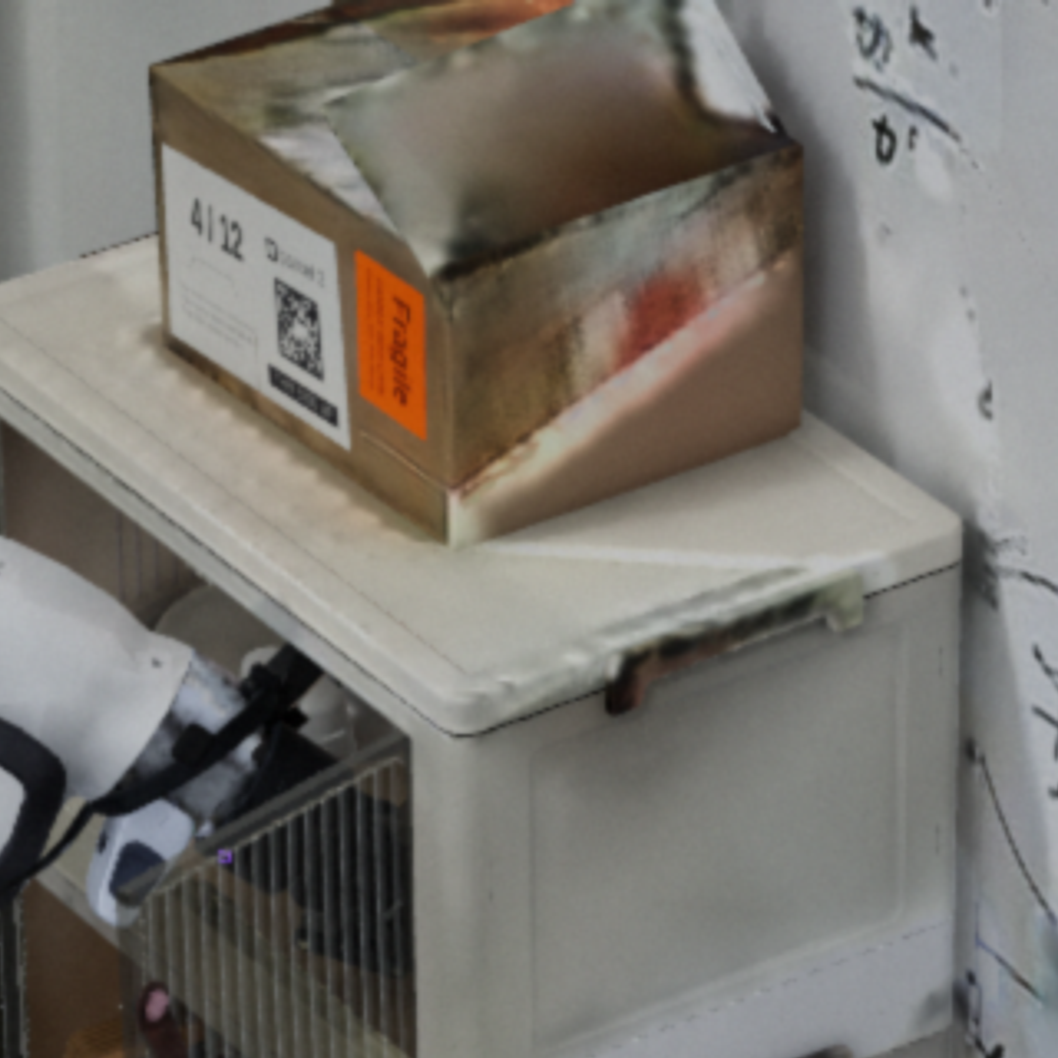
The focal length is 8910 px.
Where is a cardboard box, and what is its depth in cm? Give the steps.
Pixel: (570, 289)
Endpoints: (159, 276), (802, 276)
Apparent span = 802 - 159 = 643 px
Actual span ≈ 32.5 cm
Distance from the camera = focal length · actual span / apparent span = 8910 · 32.5 / 643 = 450.3 cm
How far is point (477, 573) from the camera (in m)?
4.225
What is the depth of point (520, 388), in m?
4.220
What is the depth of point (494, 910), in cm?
419.5
